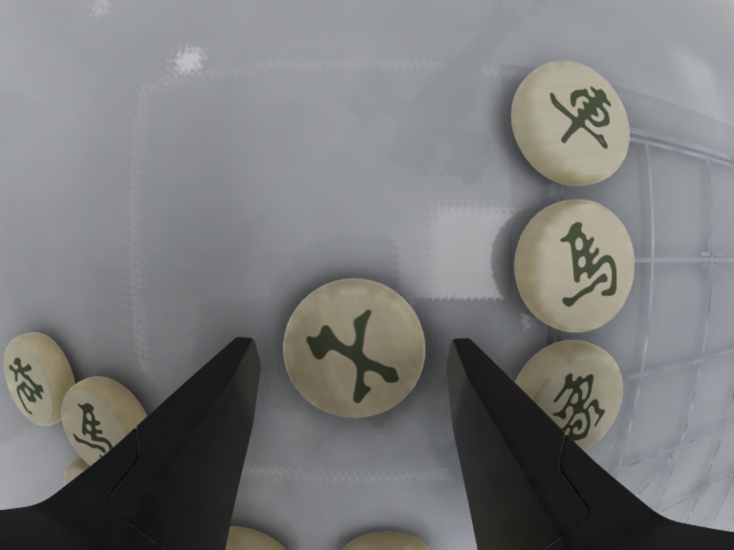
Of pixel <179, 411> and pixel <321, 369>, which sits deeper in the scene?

Pixel <321, 369>.

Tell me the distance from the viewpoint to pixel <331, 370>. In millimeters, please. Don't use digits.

Eighty-six millimetres.

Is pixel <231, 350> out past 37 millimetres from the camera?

Yes.

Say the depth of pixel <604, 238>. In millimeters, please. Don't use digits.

Eighty millimetres.

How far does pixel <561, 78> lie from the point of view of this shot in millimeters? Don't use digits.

Seventy-six millimetres.

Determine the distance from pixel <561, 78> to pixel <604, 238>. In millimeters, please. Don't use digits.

Forty-four millimetres.

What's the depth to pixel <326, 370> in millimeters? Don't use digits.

Eighty-six millimetres.

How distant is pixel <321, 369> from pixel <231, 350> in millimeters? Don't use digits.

Twenty-three millimetres.

